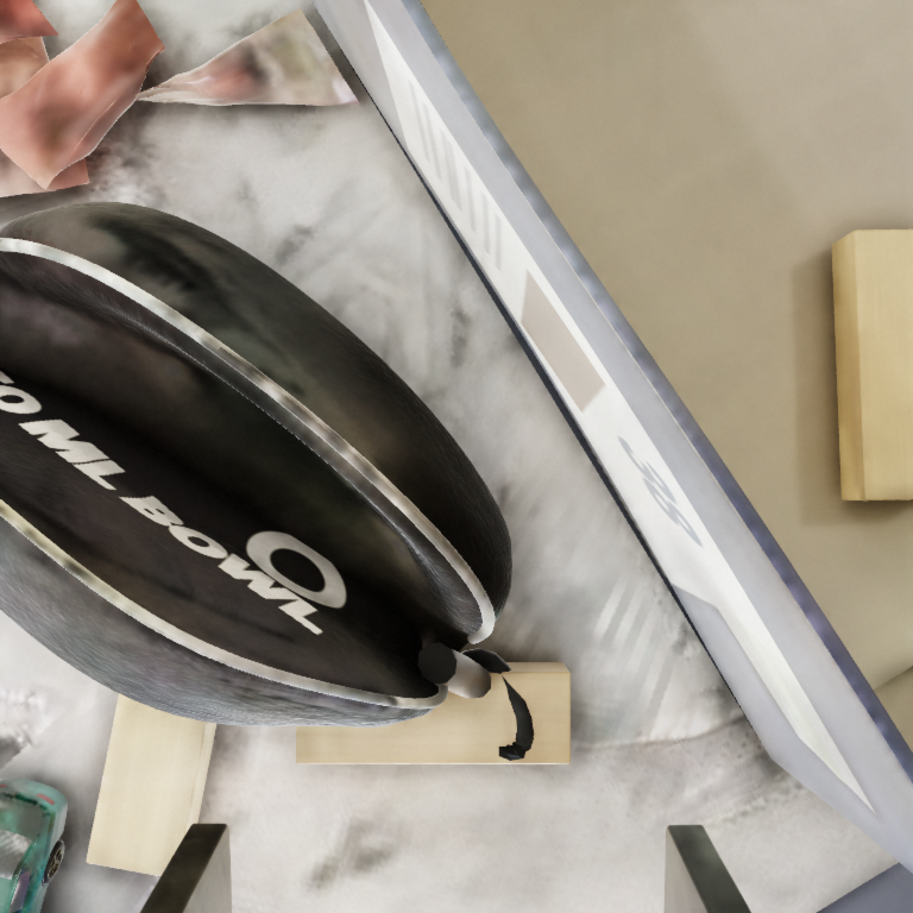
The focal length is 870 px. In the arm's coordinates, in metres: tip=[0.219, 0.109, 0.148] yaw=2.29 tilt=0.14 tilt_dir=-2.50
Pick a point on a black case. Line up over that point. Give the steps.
Black case: at (174, 561)
Going straight down, the gripper lands at: (447, 757)
Gap right in the picture ≈ -0.062 m
Gap up in the picture ≈ 0.058 m
Picture right, in the arm's axes = (cos(yaw), sin(yaw)) = (cos(2.29), sin(2.29)) = (-0.659, 0.752)
Picture up, in the arm's axes = (-sin(yaw), cos(yaw)) = (-0.752, -0.659)
Move = gap right × picture right + gap up × picture up = -0.062 × (-0.659, 0.752) + 0.058 × (-0.752, -0.659) = (-0.003, -0.085) m
Goal = tip + move = (0.219, 0.109) + (-0.003, -0.085) = (0.216, 0.024) m
Distance to move = √((-0.003)² + (-0.085)²) = 0.085 m
Already lined up (within 0.02 m)? 0.085 ≥ 0.02, so no
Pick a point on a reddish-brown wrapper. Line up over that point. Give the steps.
Reddish-brown wrapper: at (90, 80)
Going straight down, the gripper lands at: (447, 757)
Gap right in the picture ≈ -0.100 m
Gap up in the picture ≈ 0.189 m
Picture right, in the arm's axes = (cos(yaw), sin(yaw)) = (cos(2.29), sin(2.29)) = (-0.659, 0.752)
Picture up, in the arm's axes = (-sin(yaw), cos(yaw)) = (-0.752, -0.659)
Move = gap right × picture right + gap up × picture up = -0.100 × (-0.659, 0.752) + 0.189 × (-0.752, -0.659) = (-0.076, -0.200) m
Goal = tip + move = (0.219, 0.109) + (-0.076, -0.200) = (0.143, -0.091) m
Distance to move = √((-0.076)² + (-0.200)²) = 0.214 m
Already lined up (within 0.02 m)? 0.214 ≥ 0.02, so no
